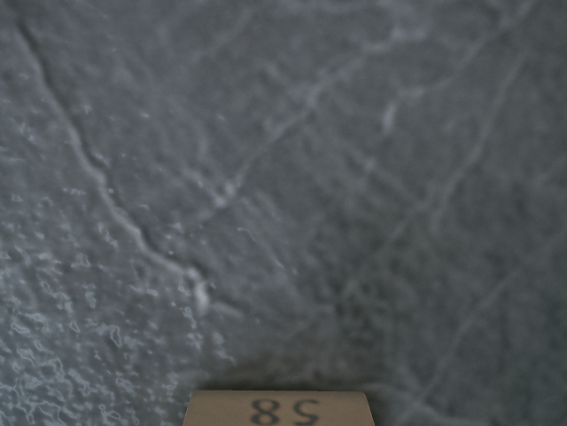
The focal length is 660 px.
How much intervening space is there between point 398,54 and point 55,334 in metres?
0.060

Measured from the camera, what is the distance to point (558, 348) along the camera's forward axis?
0.093 m

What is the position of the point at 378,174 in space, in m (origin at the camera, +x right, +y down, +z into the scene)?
(0.013, -0.005, 0.088)

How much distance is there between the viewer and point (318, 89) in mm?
86

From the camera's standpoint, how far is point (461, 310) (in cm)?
9.2

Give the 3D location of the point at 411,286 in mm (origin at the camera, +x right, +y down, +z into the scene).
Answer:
(18, 10, 91)

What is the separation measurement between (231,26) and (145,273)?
3.5cm

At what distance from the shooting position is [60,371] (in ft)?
0.305

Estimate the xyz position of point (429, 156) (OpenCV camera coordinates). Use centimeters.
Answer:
(1.9, -0.7, 8.8)

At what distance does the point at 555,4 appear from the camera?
85 millimetres

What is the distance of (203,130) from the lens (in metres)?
0.087

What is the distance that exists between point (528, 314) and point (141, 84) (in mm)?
61

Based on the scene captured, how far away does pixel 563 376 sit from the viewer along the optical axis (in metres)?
0.093

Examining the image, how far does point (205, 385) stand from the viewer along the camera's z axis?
9.3cm

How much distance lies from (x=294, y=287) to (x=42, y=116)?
1.58 inches

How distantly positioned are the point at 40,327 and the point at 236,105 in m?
0.041

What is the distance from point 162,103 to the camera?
0.284 ft
